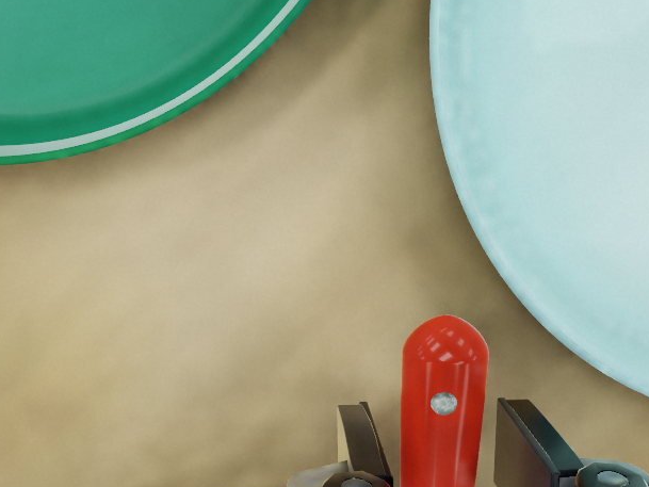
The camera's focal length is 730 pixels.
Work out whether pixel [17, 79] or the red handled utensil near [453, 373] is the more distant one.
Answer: pixel [17, 79]
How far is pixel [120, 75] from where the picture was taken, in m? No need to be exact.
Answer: around 0.18 metres
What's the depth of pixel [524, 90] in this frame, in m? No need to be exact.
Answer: around 0.18 metres
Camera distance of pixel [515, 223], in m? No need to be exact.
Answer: around 0.19 metres
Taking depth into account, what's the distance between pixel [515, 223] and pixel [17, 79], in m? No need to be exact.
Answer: around 0.13 metres
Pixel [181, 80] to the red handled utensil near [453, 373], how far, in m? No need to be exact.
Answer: around 0.09 metres
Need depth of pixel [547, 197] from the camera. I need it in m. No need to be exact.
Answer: around 0.19 metres
